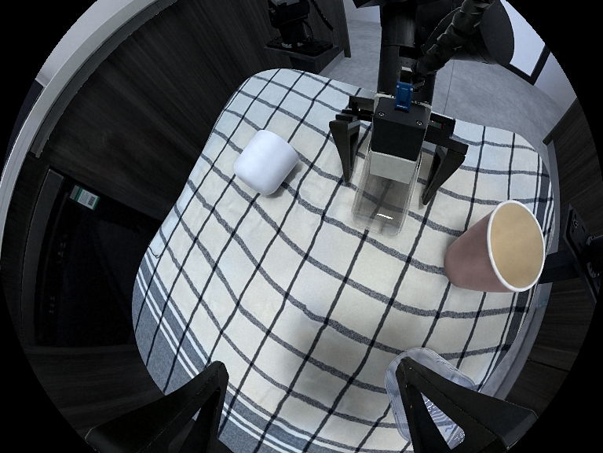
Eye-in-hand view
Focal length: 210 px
Quick one: depth of the white cup at 257,163? I need it in cm. Don't use digits.
Answer:
Twenty-three centimetres.
What's the distance from my viewpoint to the pink cup at 478,272? I need it in cm. Don't use digits.
Answer:
Twelve centimetres.
distance camera pixel 140,351
I need it in cm. Don't use digits.
Answer:
Twenty-seven centimetres.
What's the straight distance from the white cup at 257,163 over to the pink cup at 478,272? I need it in cm. Don't use digits.
Answer:
Twenty-five centimetres.
Which of pixel 512,205 and pixel 183,339 is the camera farther from?
Answer:
Pixel 183,339.
Give me the range from the camera to pixel 247,303. I need it in cm. Don't use digits.
Answer:
Twenty-five centimetres.
What's the distance to pixel 238,194 from the camera position? I need it in cm. Don't use digits.
Answer:
Thirty centimetres.
Measure how far pixel 247,303 and pixel 183,339 are from each other. I need it in cm. Don't use digits.
Answer:
Fourteen centimetres.
